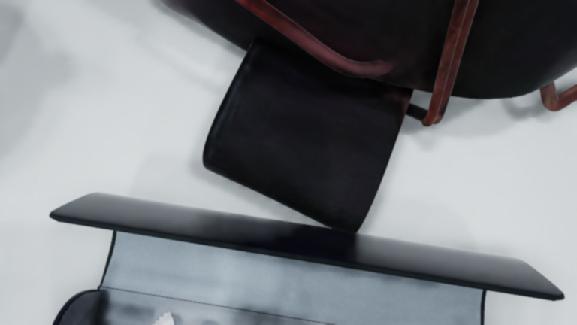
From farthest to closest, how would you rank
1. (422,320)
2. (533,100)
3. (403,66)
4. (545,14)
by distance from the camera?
1. (533,100)
2. (422,320)
3. (403,66)
4. (545,14)

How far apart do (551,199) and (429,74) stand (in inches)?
3.95

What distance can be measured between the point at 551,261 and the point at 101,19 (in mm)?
238

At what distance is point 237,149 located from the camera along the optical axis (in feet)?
0.544

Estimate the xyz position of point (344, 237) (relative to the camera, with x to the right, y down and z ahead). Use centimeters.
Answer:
(2.0, 2.7, 15.9)

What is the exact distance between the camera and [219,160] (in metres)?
0.169

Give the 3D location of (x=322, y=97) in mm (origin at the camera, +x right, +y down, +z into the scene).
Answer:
(13, -25, 168)

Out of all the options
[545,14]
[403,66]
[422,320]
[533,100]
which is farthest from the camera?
[533,100]

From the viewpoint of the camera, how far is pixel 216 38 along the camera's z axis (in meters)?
0.216

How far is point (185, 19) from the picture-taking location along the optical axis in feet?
0.715

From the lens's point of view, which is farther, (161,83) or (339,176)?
(161,83)

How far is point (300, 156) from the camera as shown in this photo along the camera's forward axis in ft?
0.536

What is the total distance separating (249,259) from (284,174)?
0.163ft

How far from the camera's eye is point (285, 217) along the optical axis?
0.654ft

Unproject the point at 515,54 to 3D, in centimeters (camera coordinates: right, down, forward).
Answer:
(7.0, -3.3, 13.7)

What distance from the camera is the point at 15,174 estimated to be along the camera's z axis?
20.3cm

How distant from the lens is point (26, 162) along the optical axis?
0.669 feet

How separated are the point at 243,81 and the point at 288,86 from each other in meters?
0.017

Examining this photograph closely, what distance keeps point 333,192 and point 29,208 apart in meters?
0.139

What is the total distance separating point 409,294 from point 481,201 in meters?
0.054

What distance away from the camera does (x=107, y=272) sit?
19.1 cm

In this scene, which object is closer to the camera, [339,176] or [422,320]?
[339,176]

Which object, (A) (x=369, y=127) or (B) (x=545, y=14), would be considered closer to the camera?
(B) (x=545, y=14)
